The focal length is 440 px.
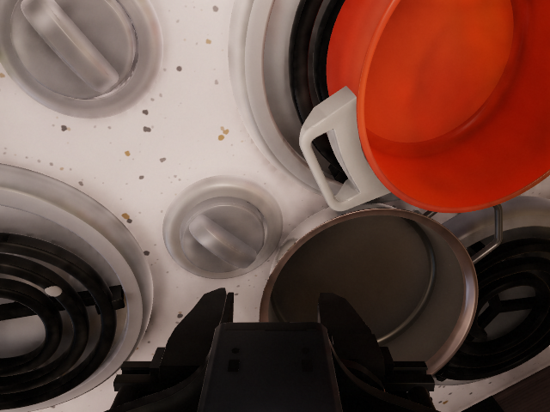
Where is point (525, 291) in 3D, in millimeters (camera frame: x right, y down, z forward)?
(148, 51, 260)

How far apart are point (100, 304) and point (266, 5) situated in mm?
135

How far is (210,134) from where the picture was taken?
178 millimetres

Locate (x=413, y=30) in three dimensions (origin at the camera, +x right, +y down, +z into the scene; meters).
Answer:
(0.048, -0.061, 0.152)

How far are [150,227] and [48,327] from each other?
0.193 feet

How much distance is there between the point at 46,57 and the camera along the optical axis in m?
0.142

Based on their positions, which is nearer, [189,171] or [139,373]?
[139,373]

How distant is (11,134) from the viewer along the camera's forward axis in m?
0.162

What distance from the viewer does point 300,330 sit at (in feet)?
0.360

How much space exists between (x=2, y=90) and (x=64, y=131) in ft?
0.077

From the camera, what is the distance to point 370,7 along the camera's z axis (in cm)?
11.7

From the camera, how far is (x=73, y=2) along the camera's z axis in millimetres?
136

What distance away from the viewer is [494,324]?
27.0 cm

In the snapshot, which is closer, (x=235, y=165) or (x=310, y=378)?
(x=310, y=378)

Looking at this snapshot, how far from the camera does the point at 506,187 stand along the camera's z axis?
0.491 ft

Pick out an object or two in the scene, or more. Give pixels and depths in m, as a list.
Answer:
- stove knob (212, 222): 0.184 m

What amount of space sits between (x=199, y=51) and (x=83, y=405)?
0.649 feet

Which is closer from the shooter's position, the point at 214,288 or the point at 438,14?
the point at 438,14
